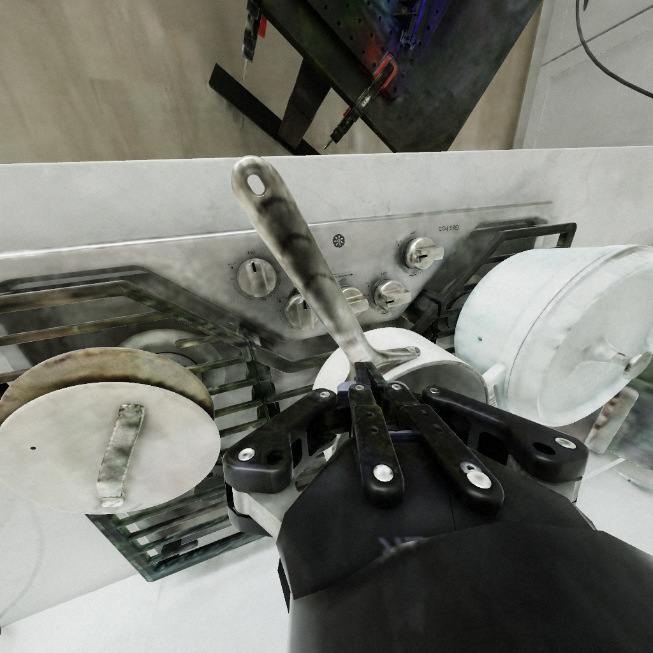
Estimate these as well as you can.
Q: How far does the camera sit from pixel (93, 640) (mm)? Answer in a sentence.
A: Looking through the camera, pixel (93, 640) is about 364 mm away.
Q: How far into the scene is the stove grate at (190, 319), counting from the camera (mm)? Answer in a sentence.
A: The depth of the stove grate at (190, 319) is 243 mm.
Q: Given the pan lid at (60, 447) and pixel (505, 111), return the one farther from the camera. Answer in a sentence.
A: Depth comparison of the pan lid at (60, 447) and pixel (505, 111): the farther is pixel (505, 111).
